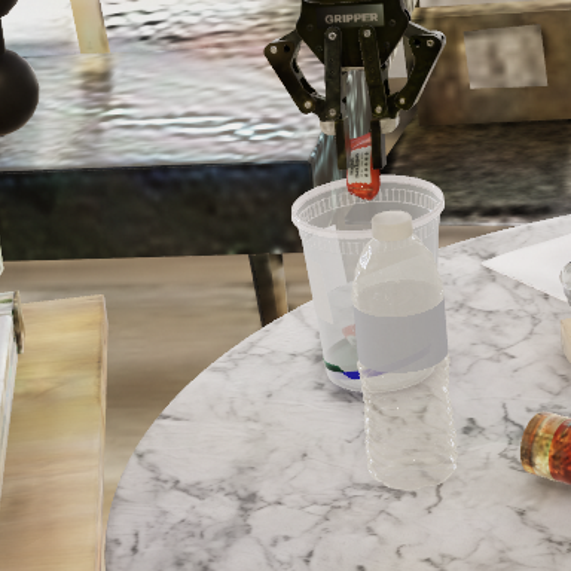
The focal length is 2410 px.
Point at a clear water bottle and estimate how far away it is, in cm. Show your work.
Pixel: (390, 286)
Opposite edges: (356, 366), (450, 358)
Size in pixels = √((450 - 356)² + (366 - 358)²) = 94 px
Physical size ≈ 6.5 cm
Depth = focal length · physical size / size in pixels = 2410 · 6.5 / 94 = 166.6 cm
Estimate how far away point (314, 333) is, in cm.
194.6
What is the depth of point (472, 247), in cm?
207.5
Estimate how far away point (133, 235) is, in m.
3.358
